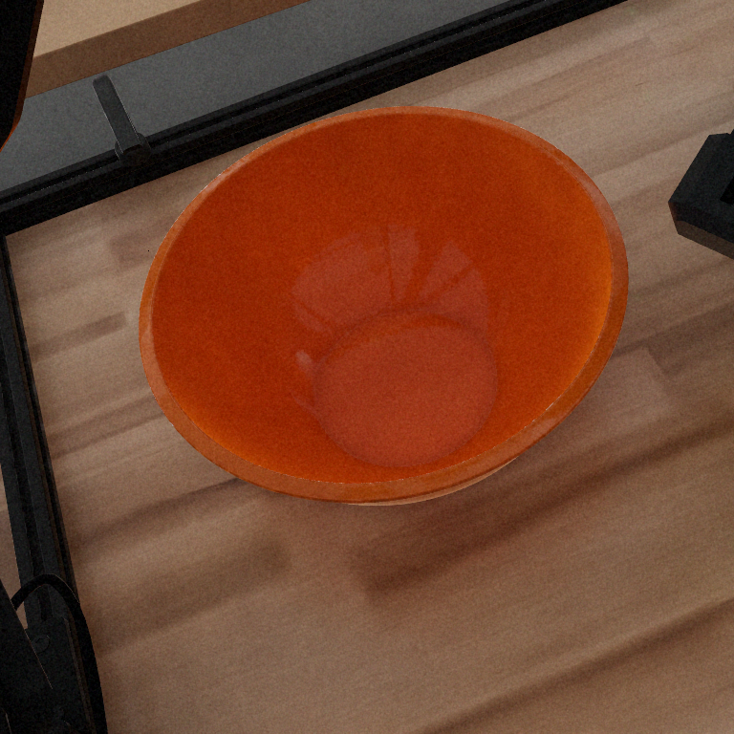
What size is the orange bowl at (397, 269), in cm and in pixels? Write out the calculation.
Physical size: about 21.8 cm
Opposite edges: (140, 305), (625, 305)
Size in the image = 625 - 140 = 485 px
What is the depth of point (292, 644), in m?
0.45
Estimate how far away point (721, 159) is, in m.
0.39
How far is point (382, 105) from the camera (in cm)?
63.7
